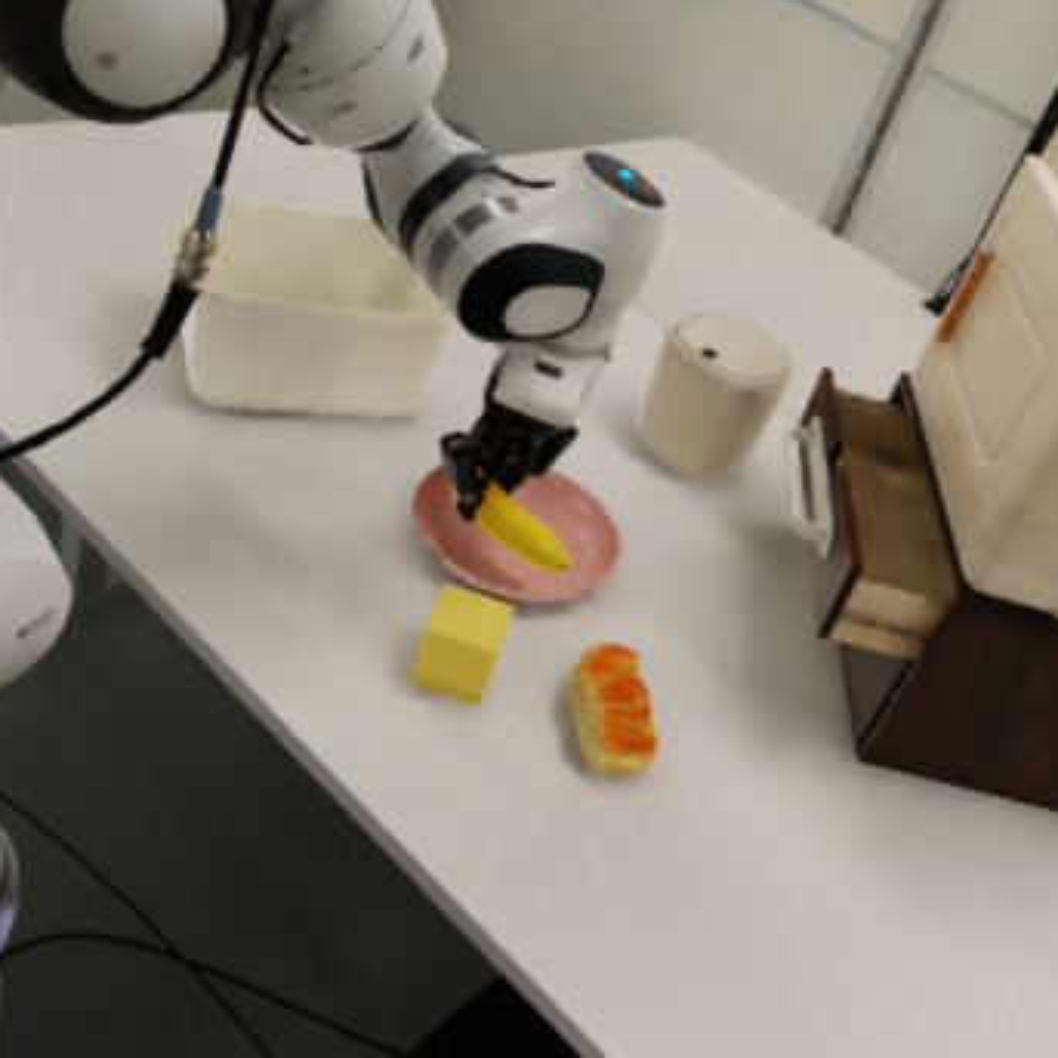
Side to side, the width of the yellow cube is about 2.4in.
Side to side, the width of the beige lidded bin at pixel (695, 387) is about 5.5in.
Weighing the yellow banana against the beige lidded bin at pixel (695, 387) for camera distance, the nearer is the yellow banana.
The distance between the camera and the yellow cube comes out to 38.5in.
